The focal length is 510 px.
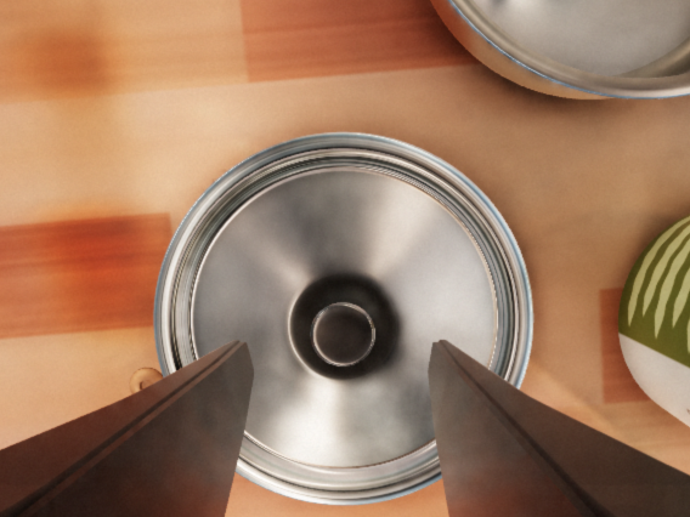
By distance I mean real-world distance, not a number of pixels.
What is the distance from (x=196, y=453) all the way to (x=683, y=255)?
106mm

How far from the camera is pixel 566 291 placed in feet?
0.419

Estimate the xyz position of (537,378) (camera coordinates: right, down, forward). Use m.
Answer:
(0.050, 0.031, 0.130)

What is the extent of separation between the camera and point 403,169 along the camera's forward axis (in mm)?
123

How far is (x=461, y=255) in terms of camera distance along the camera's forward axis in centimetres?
12.6

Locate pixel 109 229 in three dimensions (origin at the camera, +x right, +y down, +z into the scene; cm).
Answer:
(-5.9, -0.7, 12.9)

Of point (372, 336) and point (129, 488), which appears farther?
point (372, 336)

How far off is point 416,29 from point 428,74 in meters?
0.011

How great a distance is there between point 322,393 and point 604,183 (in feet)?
0.289

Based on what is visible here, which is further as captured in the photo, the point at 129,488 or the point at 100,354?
the point at 100,354

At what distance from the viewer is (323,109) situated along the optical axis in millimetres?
125

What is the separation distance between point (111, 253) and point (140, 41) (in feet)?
0.172

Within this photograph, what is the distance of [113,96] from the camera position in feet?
0.414

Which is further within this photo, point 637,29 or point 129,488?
point 637,29

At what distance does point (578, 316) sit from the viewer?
0.128 metres

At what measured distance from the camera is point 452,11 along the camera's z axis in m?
0.107

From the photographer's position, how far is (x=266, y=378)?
12.8 cm

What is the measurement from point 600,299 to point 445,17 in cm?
7.9

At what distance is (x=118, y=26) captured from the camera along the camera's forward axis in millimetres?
125

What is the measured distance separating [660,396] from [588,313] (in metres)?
0.025

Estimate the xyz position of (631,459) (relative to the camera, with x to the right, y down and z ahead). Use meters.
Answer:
(0.026, 0.018, 0.045)
